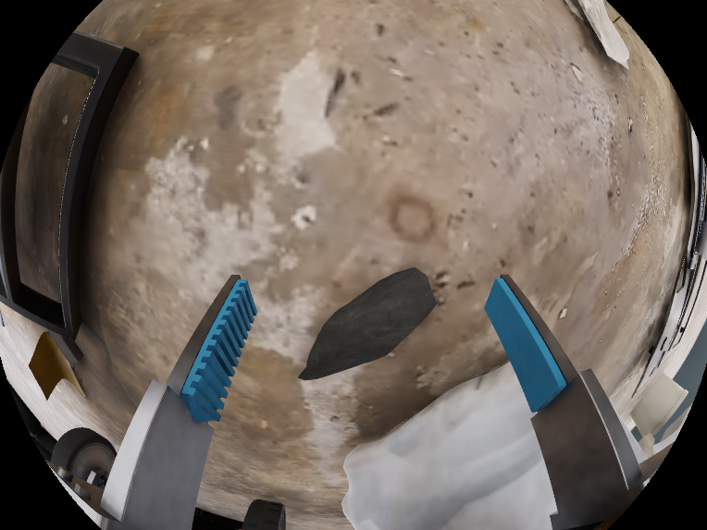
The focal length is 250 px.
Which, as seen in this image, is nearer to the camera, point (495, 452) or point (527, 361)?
point (527, 361)

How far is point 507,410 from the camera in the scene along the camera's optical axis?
0.11 m

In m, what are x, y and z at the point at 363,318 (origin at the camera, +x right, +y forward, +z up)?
(0.005, 0.129, -0.028)

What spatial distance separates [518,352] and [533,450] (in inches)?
3.61

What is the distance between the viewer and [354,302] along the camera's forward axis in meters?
0.13

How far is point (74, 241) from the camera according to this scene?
0.312ft

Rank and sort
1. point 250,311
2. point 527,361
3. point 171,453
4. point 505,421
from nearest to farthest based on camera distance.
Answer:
point 171,453 < point 527,361 < point 250,311 < point 505,421

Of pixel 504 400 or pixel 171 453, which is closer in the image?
pixel 171 453

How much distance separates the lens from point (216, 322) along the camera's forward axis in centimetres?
6.6

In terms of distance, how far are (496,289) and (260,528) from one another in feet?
1.18

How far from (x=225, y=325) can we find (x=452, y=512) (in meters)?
0.14

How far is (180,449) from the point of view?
0.04 meters

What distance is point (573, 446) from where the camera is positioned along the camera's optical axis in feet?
0.11

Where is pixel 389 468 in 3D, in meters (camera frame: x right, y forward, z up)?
(0.025, 0.134, -0.141)

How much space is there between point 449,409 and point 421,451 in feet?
0.11

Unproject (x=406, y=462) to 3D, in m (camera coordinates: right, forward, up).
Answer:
(0.034, 0.124, -0.126)

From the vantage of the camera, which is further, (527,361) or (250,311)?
(250,311)

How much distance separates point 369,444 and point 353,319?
0.14 metres

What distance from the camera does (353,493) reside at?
156mm

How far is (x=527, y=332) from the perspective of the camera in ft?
0.20

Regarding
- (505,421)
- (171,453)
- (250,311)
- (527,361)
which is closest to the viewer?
(171,453)

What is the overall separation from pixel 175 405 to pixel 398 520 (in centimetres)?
13.6

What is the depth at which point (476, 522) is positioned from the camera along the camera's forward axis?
65mm
